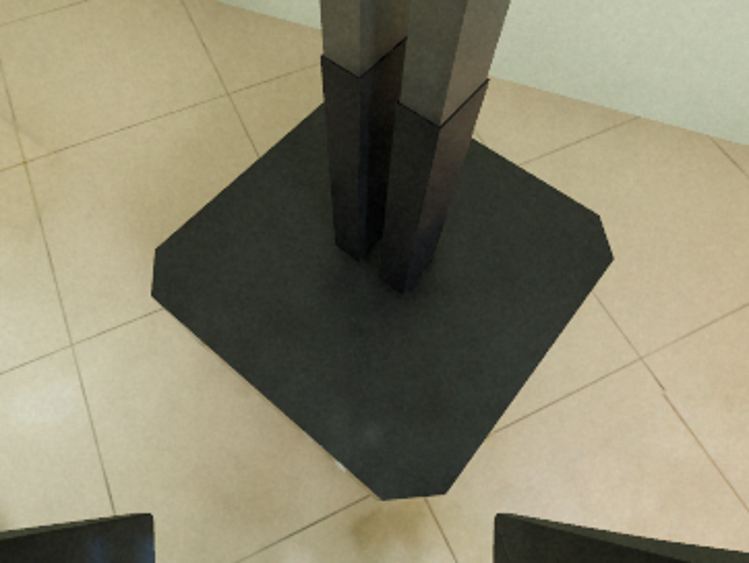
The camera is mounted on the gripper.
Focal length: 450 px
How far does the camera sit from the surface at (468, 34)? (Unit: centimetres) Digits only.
33.7
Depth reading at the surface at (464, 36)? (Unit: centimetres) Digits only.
33.4
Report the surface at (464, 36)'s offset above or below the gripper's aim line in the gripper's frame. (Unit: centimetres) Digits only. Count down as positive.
-23.7
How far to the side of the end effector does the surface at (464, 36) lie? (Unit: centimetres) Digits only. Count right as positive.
8.6
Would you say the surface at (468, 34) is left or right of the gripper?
right
